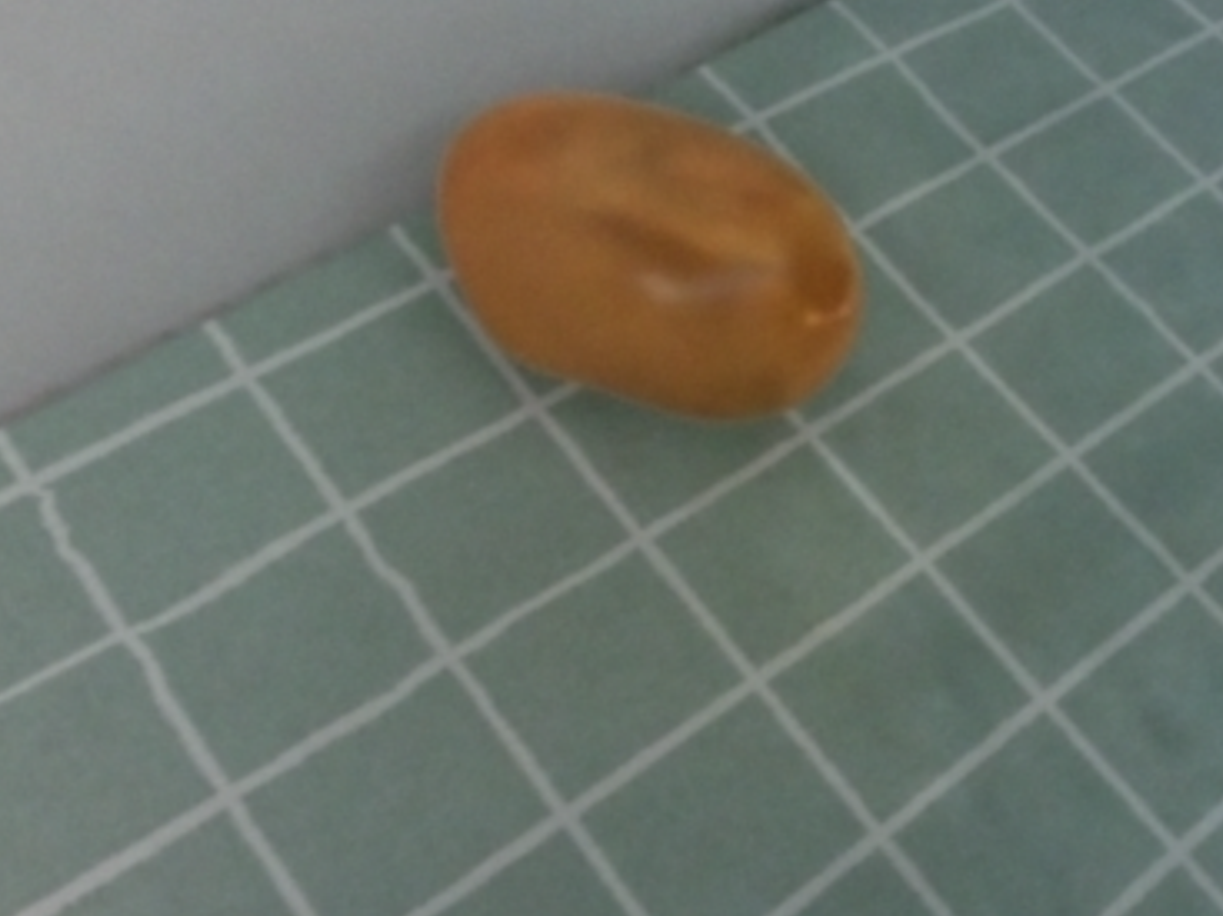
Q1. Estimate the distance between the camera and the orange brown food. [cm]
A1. around 28.9 cm

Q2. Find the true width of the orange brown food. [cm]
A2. around 6.0 cm

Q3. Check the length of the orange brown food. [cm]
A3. around 9.1 cm

